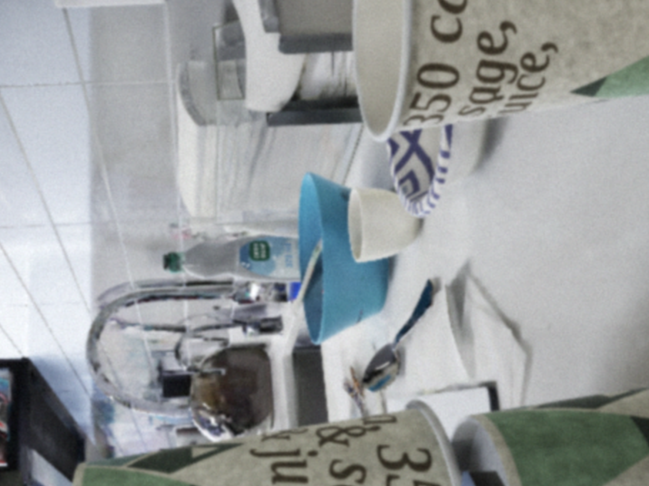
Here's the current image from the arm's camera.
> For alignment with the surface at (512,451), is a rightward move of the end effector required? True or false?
True
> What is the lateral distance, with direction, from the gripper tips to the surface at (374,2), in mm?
Right by 63 mm
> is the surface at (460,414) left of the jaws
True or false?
False
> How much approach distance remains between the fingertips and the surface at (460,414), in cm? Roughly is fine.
About 36 cm
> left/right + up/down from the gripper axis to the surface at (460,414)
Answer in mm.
Right by 167 mm and down by 204 mm
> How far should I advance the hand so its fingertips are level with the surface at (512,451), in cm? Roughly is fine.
About 3 cm
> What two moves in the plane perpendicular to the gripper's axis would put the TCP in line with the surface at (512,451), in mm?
Right by 69 mm and down by 14 mm
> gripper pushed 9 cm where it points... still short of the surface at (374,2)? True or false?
True
